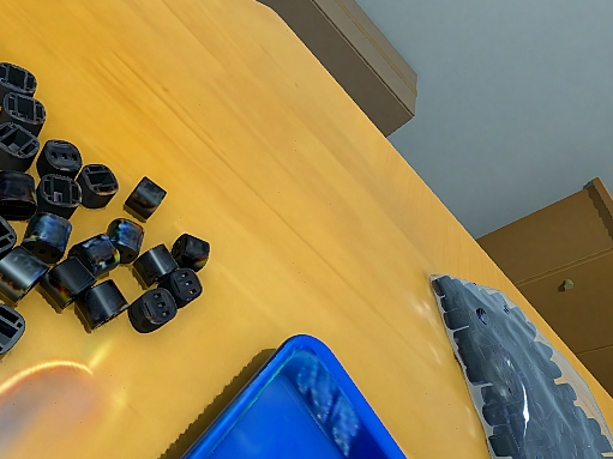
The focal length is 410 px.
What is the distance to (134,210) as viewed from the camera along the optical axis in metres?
0.18

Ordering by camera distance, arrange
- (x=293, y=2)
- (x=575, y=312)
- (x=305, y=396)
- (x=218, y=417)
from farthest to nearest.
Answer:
(x=575, y=312), (x=293, y=2), (x=305, y=396), (x=218, y=417)

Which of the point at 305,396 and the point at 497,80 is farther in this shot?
the point at 497,80

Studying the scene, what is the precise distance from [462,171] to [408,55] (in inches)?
21.70

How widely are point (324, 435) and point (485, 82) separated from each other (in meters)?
1.76

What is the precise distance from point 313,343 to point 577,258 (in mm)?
1633

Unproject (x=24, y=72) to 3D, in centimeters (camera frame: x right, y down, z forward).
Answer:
(-12.3, -6.8, 16.2)

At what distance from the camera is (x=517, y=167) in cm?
184.2

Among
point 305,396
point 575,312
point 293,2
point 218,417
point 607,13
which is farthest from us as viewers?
point 575,312

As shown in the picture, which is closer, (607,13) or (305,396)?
(305,396)

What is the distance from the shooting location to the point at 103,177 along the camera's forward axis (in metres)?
0.17

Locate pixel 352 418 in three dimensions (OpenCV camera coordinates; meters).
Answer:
(0.020, 0.090, 0.193)

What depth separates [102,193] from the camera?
0.16m

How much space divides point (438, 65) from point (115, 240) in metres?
1.76

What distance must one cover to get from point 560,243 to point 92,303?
1815 mm

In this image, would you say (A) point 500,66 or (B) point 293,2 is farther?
(A) point 500,66

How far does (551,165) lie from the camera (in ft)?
5.94

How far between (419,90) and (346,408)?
1.74 meters

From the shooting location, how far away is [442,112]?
1.79 m

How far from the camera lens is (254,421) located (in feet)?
0.57

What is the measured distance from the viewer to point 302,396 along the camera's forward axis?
0.20 m

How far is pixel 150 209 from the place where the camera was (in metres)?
0.18

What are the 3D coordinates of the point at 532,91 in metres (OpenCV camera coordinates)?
(0.810, -0.505, 1.680)
